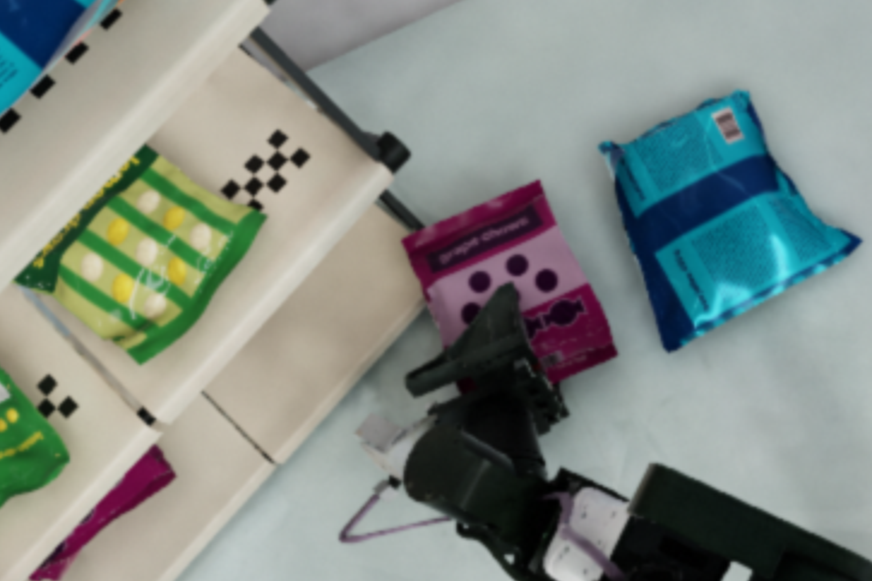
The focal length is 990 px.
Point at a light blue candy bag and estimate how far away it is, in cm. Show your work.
Location: (707, 200)
Opposite edges: (668, 120), (765, 299)
Size in the image = √((765 − 668)² + (299 − 120)²) = 204 px
True size ≈ 17.7 cm
Depth = focal length × true size ÷ size in the image = 990 × 17.7 ÷ 204 = 85.9 cm
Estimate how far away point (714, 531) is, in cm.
44.3
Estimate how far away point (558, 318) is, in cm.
81.6
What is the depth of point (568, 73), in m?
0.949
